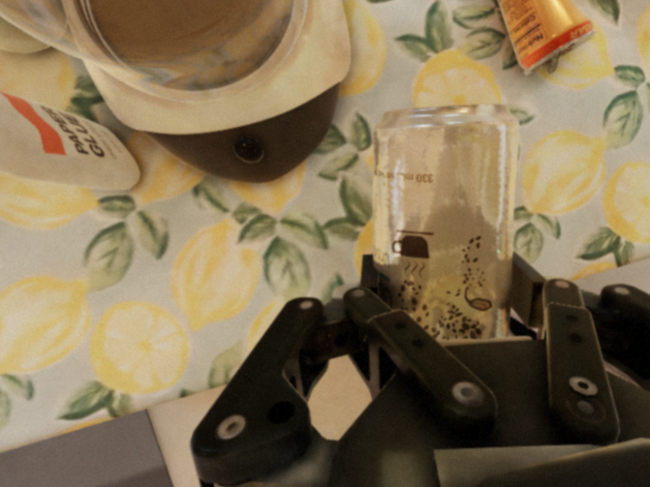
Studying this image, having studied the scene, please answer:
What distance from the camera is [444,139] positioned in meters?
0.097

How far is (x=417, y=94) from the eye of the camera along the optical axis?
25.4cm

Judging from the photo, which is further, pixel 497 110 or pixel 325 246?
pixel 325 246

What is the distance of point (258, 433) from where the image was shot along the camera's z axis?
72 millimetres

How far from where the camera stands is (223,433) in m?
0.073

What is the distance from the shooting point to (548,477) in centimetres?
3.3

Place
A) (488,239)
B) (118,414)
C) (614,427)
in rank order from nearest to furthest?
(614,427)
(488,239)
(118,414)

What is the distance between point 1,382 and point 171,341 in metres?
0.130

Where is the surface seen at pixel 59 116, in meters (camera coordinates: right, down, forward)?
(-0.160, -0.082, 0.231)

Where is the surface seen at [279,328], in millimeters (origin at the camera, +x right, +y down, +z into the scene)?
(-12, 26, 105)

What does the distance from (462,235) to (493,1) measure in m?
0.262

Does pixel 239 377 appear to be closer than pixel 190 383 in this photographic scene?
Yes

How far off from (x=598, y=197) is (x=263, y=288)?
1.011 feet

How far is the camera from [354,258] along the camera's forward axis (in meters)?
0.273

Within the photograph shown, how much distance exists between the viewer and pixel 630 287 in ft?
0.320

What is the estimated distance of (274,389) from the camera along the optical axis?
8.2cm

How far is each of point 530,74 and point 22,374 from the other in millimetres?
486

